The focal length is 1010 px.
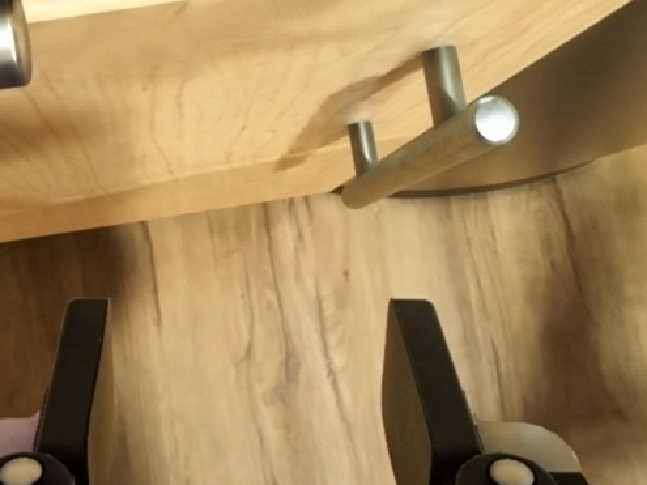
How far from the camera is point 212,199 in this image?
669mm

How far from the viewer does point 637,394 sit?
35.69 inches

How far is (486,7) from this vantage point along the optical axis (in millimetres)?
235

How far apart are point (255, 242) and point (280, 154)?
0.402 meters

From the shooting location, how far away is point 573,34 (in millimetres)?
290

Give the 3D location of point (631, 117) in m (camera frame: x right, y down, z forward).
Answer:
(0.145, -0.060, 0.499)

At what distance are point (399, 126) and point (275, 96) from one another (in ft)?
0.455

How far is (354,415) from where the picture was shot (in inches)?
34.37

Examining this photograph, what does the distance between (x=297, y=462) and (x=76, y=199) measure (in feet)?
1.360

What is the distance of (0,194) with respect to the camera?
17.28 inches

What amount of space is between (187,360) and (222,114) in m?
0.557

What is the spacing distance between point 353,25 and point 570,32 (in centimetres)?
8.3

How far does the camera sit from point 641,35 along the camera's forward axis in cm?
33.9

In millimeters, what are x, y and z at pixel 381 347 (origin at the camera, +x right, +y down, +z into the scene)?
(47, 87, 879)

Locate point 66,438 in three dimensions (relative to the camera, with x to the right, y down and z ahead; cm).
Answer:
(-3.2, 2.5, 12.7)

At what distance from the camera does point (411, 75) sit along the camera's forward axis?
1.019 feet

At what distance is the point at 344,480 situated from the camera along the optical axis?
34.22 inches
